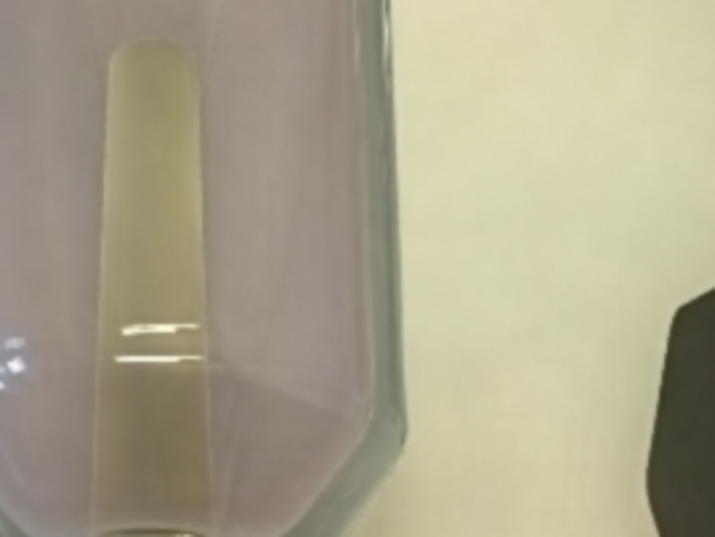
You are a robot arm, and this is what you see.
point (x=453, y=514) depth (from camera): 14.7 cm
the small translucent bottle @ (x=213, y=237) observed depth: 11.6 cm
point (x=556, y=519) ↔ the small translucent bottle @ (x=213, y=237) distance: 4.4 cm
nearer item, point (x=679, y=378) vs point (x=516, y=261): point (x=679, y=378)
sensor-to-point (x=556, y=519) distance: 14.8 cm
point (x=615, y=434) camera depth: 15.1 cm
